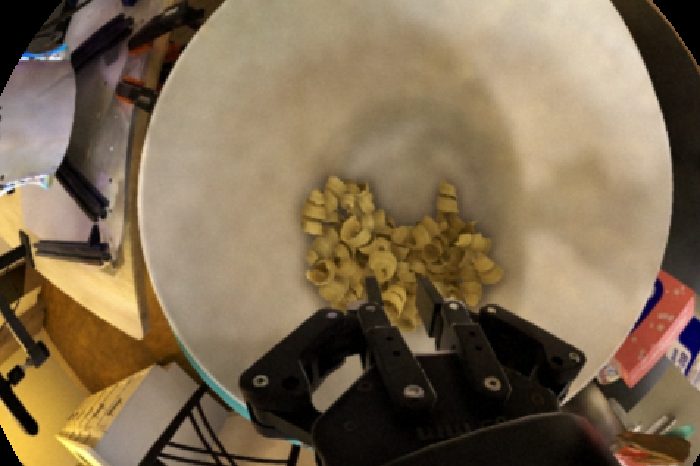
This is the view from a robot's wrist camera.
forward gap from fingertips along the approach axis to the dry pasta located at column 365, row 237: 6.0 centimeters
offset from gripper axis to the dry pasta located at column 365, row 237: Left: 1.6 centimeters and up: 1.9 centimeters
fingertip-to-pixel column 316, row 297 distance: 7.9 centimeters
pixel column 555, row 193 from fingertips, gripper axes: Right: 12.6 centimeters, up: 6.8 centimeters and forward: 1.2 centimeters
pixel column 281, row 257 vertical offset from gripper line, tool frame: Up: 0.8 centimeters
